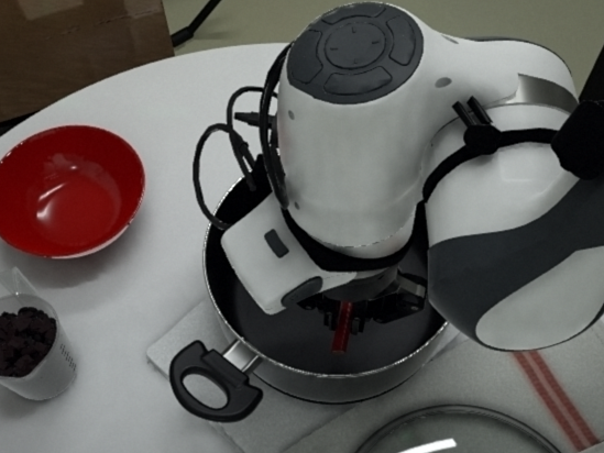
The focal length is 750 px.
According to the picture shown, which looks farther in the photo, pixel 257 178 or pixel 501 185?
pixel 257 178

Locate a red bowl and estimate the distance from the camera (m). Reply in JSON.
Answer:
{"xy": [77, 210], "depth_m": 0.834}

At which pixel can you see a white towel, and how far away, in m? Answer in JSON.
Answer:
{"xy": [262, 444], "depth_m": 0.699}

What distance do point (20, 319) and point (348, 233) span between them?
0.37 metres

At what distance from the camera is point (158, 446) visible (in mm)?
708

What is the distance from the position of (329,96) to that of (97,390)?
47.7cm

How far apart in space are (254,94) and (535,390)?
1.550 feet

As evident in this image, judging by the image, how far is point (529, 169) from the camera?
0.38 metres

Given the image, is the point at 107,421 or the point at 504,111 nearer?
the point at 504,111

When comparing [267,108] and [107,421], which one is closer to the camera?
[267,108]

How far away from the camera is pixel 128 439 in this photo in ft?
2.34

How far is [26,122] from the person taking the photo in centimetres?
90.1

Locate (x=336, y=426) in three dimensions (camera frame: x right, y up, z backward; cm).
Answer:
(3.2, -18.9, -70.4)

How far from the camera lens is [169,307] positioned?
780 mm

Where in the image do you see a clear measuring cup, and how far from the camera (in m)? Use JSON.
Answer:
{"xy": [3, 286], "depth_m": 0.696}

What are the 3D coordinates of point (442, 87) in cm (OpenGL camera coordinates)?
(7.3, 7.2, -38.7)

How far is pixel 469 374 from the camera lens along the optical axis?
2.388 ft

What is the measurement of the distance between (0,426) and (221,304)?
0.774 ft

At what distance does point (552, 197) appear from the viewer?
0.34 m

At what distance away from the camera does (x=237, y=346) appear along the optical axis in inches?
25.46
